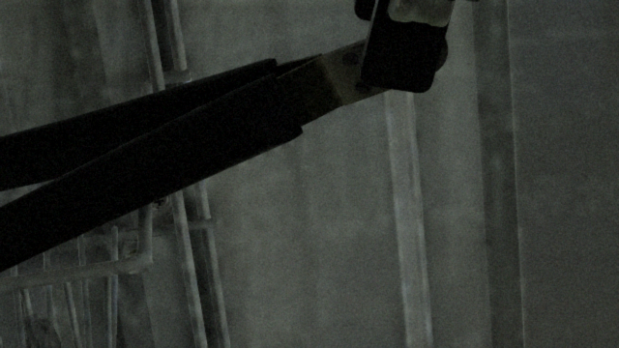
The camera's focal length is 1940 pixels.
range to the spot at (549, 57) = 72 centimetres.
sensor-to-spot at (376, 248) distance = 76 centimetres.
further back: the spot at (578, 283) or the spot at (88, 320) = The spot at (578, 283).
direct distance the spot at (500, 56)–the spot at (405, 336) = 13 centimetres.
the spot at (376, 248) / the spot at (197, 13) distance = 13 centimetres.
